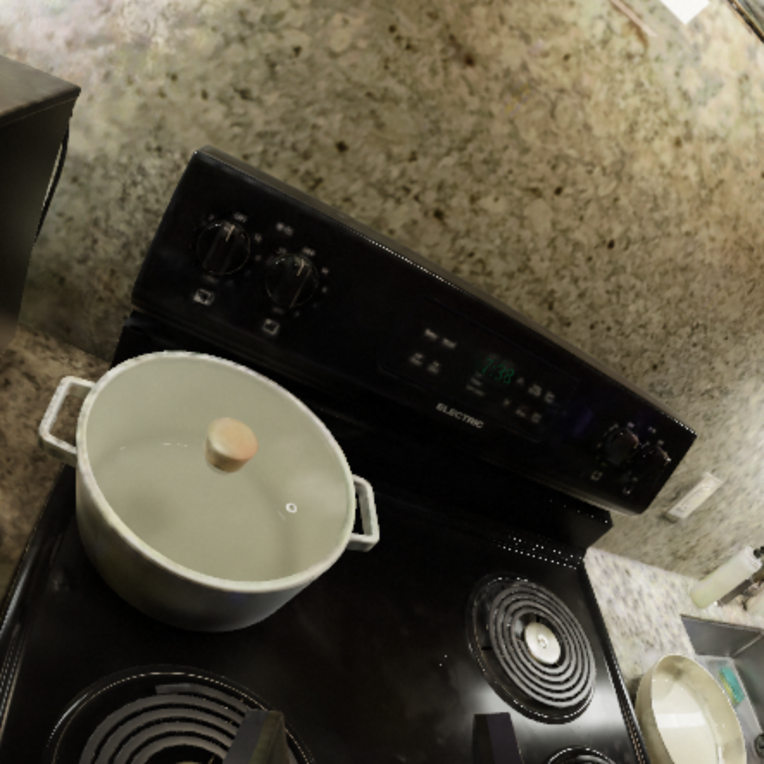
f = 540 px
Does the white pot near [223, 606] appear on the left or right relative to the tool tip? Left.
Along the tool's pointing axis, how far past the tip is the stove knob near [221, 247], in centimeters? Round it. 35cm.
How far should the hand move laterally to line up with the stove knob near [221, 247], in centimeters? Round it. Left 16cm.
Along the approach direction, how far is the white pot near [223, 606] past the fingertips, in centimeters? Round it. 26cm.
Would lining up on the pot lid near [221, 450] mean heading right? No.
Is the stove knob near [221, 247] higher or lower than the gripper's aim point in the wrist camera, and by what distance, in centimeters? Round it. Up 20cm.
Before grasping, in my camera's picture, do I need to go up or down to point straight at the pot lid near [221, 450]? Up.
